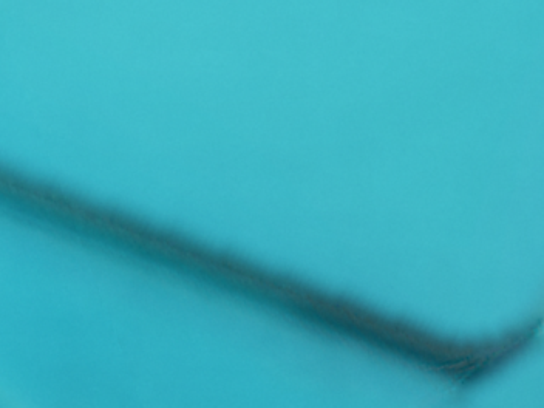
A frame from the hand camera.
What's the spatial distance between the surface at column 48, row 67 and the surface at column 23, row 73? roughly 0.3 cm
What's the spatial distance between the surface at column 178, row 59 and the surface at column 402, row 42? roughly 2.7 cm
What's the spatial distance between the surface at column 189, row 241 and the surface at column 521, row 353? roughly 4.4 cm
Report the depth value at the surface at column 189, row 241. roughly 15.7 cm
